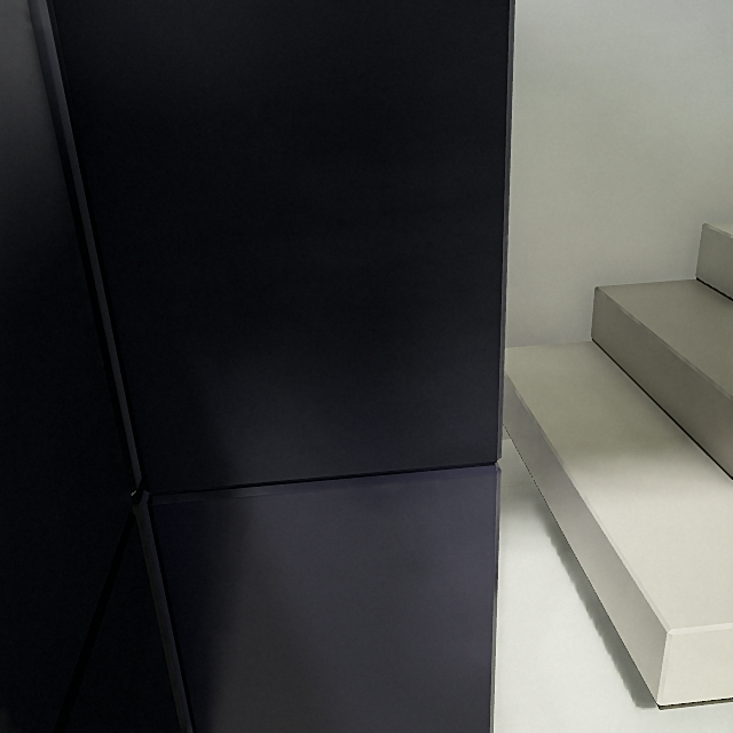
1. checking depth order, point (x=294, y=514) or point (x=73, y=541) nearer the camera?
Point (x=73, y=541).
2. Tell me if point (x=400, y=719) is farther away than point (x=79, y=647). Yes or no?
Yes.
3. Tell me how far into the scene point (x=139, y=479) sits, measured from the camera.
156 mm.
